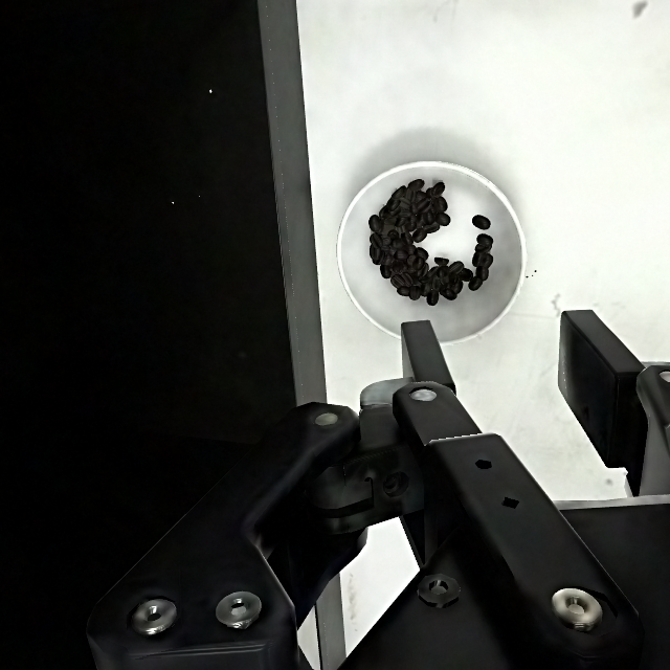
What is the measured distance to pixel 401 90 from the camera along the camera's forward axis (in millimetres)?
428

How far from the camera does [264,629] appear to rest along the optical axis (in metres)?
0.076

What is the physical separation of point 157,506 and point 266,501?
0.340m

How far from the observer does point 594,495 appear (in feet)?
1.614

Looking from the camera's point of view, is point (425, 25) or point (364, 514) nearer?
point (364, 514)

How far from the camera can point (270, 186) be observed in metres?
0.396

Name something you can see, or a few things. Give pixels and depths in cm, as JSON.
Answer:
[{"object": "white bowl", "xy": [357, 266], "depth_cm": 44.9}]

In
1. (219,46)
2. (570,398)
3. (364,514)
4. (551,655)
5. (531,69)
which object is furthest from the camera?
(531,69)

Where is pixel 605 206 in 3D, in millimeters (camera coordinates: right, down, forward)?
(166, -79, 415)

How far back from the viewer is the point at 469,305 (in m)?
0.451

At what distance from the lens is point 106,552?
376mm

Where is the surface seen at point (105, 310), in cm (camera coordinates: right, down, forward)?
(-16.0, -1.7, 47.1)

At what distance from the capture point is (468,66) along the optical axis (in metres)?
0.410

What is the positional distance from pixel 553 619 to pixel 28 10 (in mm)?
400

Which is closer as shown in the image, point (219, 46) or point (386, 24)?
point (219, 46)

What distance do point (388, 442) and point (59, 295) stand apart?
0.416m

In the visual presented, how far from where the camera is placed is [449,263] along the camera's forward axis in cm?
45.7

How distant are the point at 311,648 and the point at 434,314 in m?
0.268
